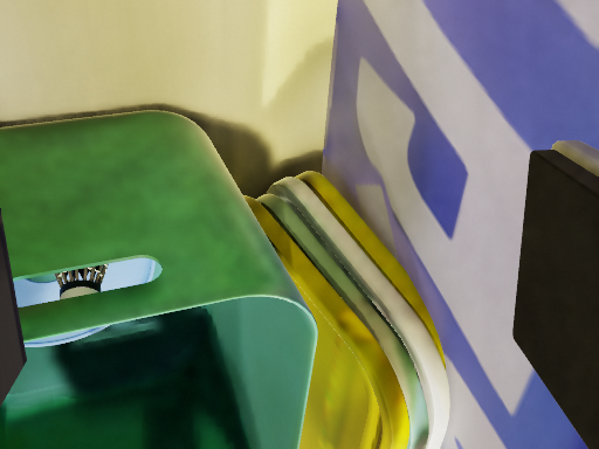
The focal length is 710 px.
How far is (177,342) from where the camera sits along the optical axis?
652mm

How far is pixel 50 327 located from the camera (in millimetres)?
313

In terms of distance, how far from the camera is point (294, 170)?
1.859ft

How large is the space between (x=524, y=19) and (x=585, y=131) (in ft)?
0.182

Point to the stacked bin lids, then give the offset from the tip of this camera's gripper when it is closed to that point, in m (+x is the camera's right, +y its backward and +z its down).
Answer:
(343, 215), offset (0.034, -0.393, -0.011)

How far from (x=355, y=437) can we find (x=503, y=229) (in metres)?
0.218

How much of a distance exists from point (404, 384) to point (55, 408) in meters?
0.354

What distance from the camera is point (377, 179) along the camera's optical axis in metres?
0.470

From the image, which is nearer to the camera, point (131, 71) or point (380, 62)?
point (380, 62)

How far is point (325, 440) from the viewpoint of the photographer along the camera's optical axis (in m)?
0.529

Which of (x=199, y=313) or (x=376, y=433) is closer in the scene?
(x=376, y=433)

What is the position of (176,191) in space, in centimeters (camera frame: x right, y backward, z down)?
(-6.9, -40.0, -1.9)

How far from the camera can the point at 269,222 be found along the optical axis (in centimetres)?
49.8

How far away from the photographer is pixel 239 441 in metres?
0.599

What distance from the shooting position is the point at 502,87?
0.307m

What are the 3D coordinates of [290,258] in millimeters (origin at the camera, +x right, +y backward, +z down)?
(-6, -474, 23)

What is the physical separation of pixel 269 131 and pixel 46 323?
26.1 centimetres

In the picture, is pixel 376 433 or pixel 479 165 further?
pixel 376 433
